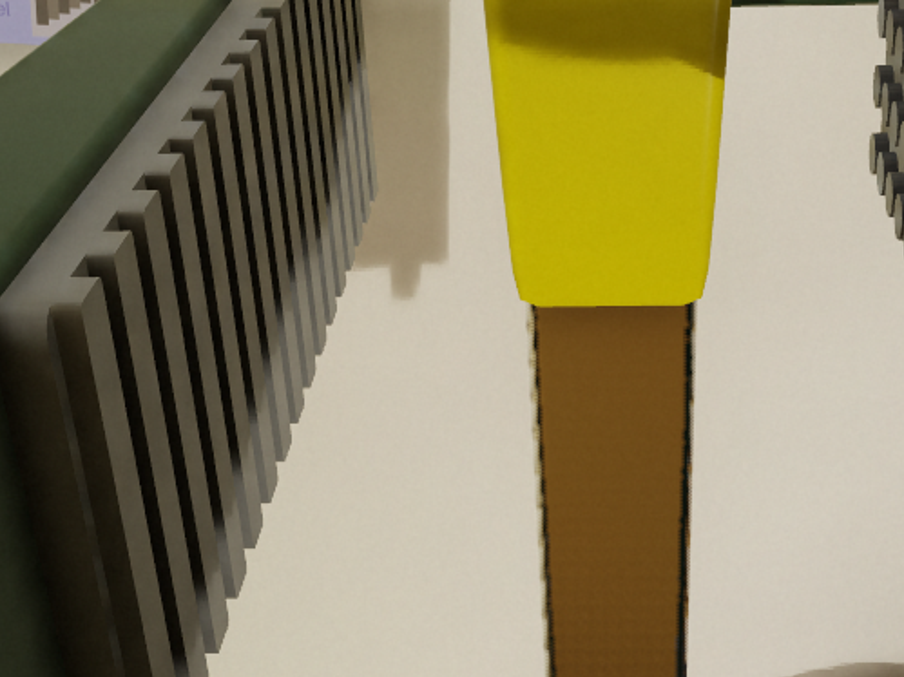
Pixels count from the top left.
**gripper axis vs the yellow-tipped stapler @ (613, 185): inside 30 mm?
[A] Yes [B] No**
[A]

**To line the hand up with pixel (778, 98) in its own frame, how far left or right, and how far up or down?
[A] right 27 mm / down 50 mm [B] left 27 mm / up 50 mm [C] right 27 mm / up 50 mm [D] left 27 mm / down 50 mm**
[A]

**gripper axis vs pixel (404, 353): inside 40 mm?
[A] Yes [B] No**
[B]

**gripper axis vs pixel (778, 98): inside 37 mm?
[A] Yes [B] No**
[B]

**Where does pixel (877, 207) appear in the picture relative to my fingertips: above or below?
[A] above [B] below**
[B]

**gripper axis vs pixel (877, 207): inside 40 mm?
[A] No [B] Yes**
[A]

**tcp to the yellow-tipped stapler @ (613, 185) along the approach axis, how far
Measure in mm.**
10 mm.

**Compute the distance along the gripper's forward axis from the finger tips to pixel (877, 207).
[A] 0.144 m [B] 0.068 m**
[A]

